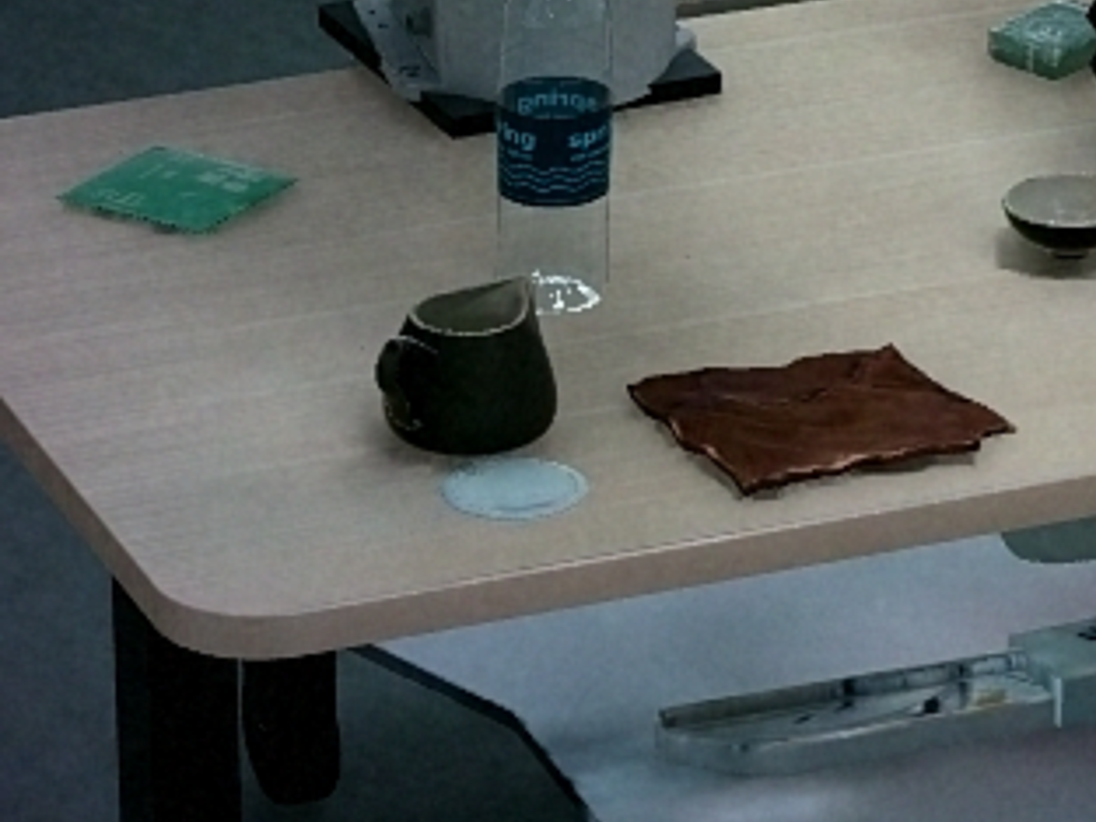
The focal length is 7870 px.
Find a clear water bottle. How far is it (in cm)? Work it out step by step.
Position in the image: (540, 166)
Edge pixels: (497, 136), (612, 136)
Span in pixels = 612 − 497 = 115 px
True span ≈ 6.2 cm
Distance = focal length × true span ÷ span in pixels = 7870 × 6.2 ÷ 115 = 424.3 cm
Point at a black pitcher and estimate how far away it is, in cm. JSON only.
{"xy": [491, 365], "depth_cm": 409.4}
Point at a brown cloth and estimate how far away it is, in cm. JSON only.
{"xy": [824, 431], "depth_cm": 413.7}
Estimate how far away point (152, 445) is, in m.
4.120
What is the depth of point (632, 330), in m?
4.279
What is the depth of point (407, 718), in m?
5.415
